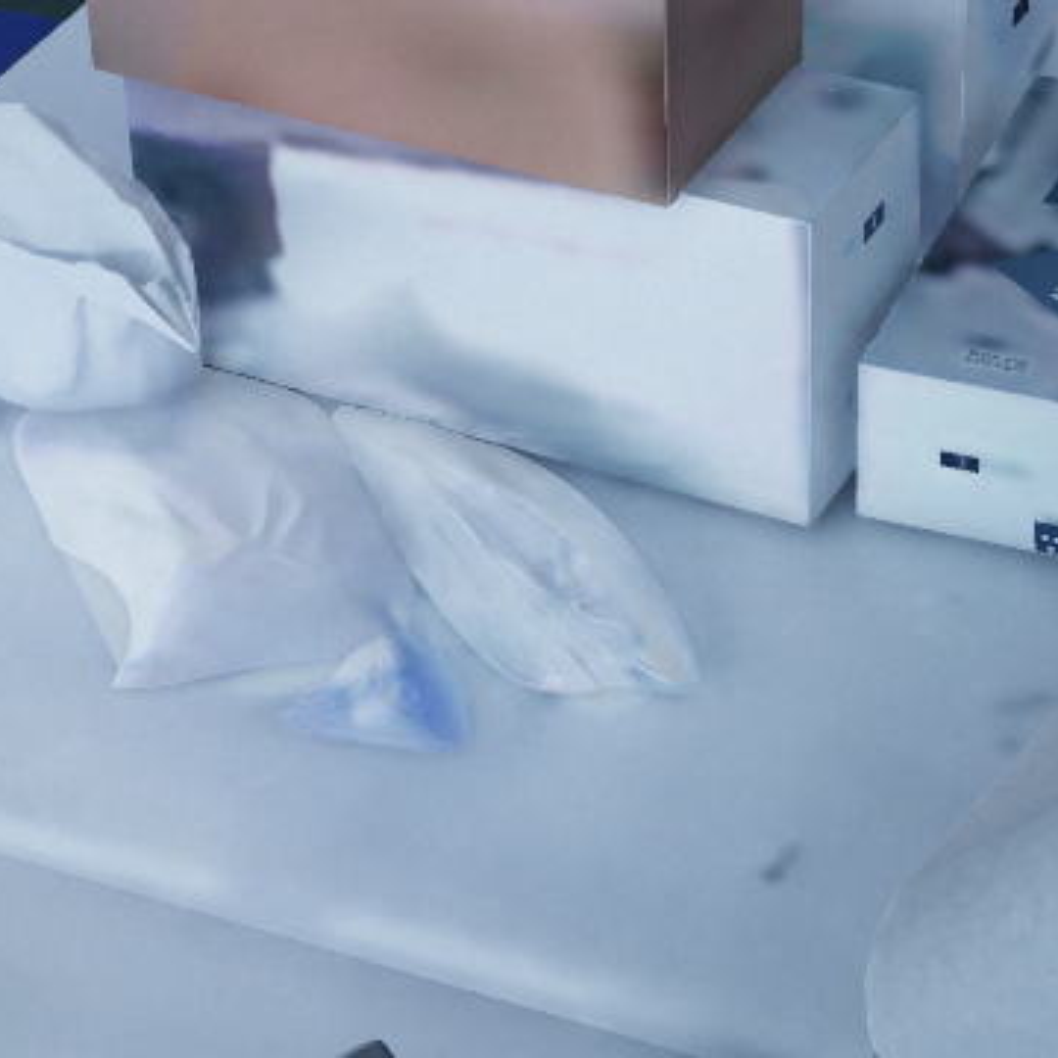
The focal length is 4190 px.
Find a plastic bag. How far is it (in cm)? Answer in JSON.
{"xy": [186, 506], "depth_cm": 210.9}
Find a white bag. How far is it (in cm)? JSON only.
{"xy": [80, 245], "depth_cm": 210.4}
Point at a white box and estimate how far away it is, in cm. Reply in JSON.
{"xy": [959, 439], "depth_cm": 206.8}
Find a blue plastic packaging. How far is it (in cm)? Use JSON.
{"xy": [407, 703], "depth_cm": 200.3}
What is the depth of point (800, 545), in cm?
210.4
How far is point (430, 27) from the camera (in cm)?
203.7
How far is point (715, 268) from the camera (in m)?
2.05
